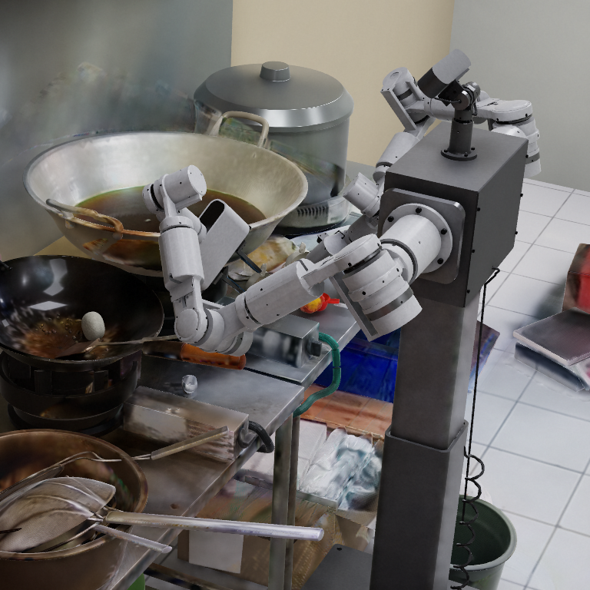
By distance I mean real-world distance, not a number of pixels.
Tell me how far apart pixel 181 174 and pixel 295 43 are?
7.569 feet

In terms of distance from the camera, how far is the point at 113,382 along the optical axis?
9.666 feet

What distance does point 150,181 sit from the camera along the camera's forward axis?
134.23 inches

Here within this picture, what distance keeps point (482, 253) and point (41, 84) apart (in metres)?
1.323

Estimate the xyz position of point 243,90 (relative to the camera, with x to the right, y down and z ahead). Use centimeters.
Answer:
(-13.2, -52.1, 365.7)

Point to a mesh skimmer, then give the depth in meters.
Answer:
[61,512], 2.356 meters

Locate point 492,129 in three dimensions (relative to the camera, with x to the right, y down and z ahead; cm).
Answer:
(42.0, -35.2, 305.1)

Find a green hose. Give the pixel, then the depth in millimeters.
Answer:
(338,373), 3207 millimeters

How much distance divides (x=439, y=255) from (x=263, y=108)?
3.826 feet

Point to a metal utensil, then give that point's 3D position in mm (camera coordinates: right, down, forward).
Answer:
[51,471], at (-428, 309, 2519)

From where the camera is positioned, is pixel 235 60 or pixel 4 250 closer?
pixel 4 250

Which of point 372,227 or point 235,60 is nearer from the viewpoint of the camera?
point 372,227

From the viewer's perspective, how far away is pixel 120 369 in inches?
114.37

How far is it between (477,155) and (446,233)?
225mm

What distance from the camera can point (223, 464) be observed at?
109.77 inches

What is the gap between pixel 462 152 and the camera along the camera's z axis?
2637 millimetres

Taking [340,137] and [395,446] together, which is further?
[340,137]

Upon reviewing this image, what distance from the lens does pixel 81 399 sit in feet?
9.088

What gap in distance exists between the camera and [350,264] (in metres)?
2.340

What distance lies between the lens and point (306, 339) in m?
3.123
